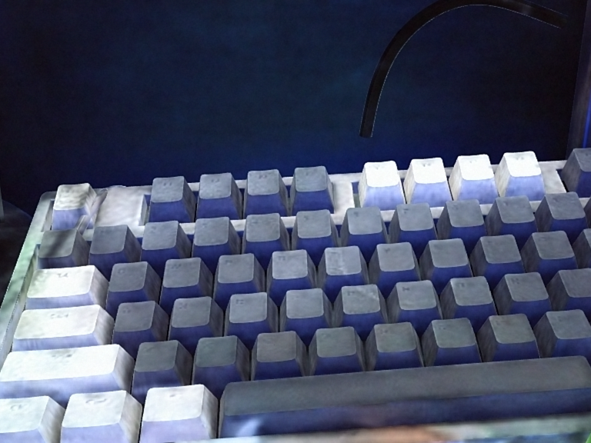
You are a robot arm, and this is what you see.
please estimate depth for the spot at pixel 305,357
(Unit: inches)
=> 10.5 in
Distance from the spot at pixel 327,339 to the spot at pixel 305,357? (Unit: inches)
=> 0.4 in
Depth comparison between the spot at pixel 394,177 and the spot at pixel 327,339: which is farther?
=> the spot at pixel 394,177
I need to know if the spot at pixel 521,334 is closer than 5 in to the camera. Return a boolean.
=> false
